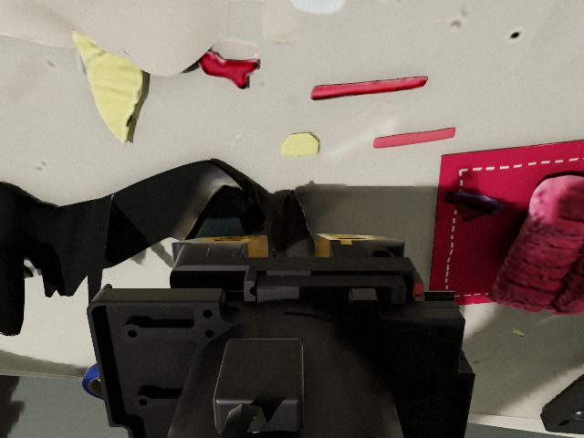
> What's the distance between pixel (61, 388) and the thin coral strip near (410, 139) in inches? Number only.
77.4
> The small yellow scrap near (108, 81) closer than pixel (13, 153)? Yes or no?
yes
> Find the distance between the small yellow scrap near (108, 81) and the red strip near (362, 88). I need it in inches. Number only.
3.7
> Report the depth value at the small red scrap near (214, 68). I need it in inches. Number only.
6.6
